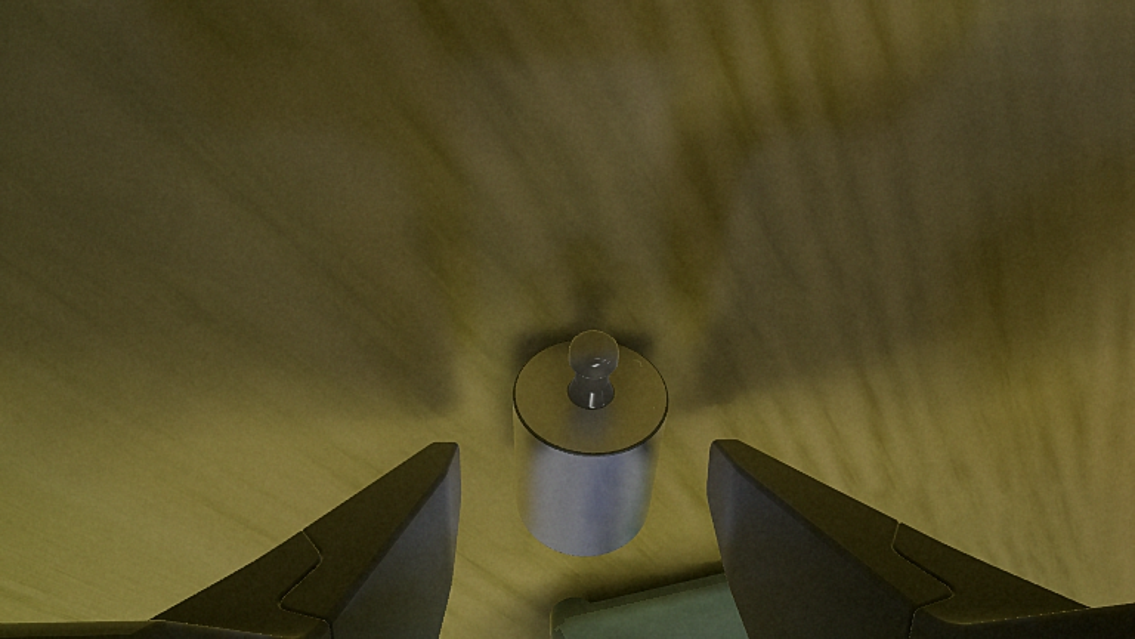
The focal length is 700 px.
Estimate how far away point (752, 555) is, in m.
0.091
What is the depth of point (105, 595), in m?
0.162
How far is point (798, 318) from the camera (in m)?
0.111
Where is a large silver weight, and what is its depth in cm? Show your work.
Location: (618, 426)
Edge pixels: (514, 443), (661, 443)
Size in pixels = 661 - 514 = 147 px
Real size ~ 2.2 cm
Distance = focal length * real size / size in pixels = 700 * 2.2 / 147 = 10.5 cm
